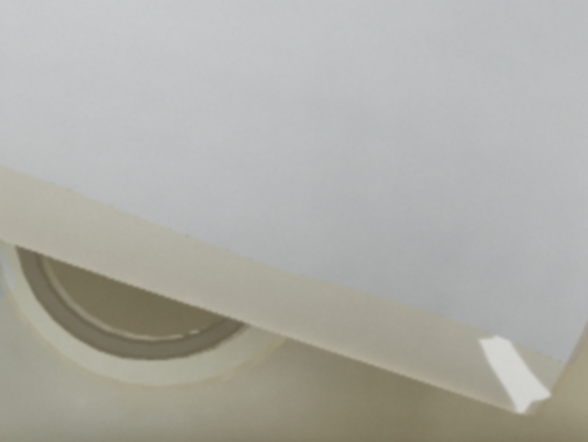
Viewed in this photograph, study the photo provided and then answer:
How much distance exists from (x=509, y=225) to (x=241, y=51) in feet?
0.084

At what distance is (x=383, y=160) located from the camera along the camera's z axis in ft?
0.416

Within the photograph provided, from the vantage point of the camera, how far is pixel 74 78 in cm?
12.9

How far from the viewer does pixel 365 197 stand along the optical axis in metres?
0.129

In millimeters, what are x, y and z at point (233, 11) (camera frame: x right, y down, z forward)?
(-5, -17, 125)

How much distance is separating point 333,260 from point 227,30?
22mm

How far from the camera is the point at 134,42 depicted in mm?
127

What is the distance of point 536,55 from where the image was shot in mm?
123

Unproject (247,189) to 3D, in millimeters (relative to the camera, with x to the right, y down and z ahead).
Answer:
(-4, -3, 131)

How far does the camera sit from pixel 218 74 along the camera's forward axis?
12.6 cm

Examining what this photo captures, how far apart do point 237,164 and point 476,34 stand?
22mm

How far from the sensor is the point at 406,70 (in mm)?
124

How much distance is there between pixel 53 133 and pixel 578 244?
0.045m

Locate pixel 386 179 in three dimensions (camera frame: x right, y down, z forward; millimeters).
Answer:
(7, -3, 127)

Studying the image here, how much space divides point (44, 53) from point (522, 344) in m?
0.047

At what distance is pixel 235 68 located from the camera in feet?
0.414

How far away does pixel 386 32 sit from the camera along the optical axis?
0.124 m
